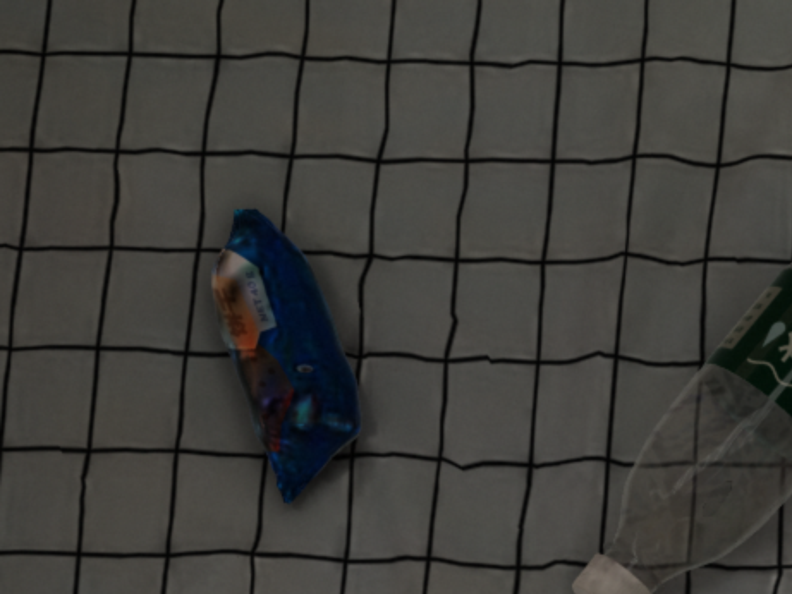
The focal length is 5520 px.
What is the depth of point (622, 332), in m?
2.361
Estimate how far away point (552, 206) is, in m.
2.393
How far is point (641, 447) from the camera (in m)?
2.348
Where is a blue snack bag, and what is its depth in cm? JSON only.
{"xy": [267, 304], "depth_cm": 233.8}
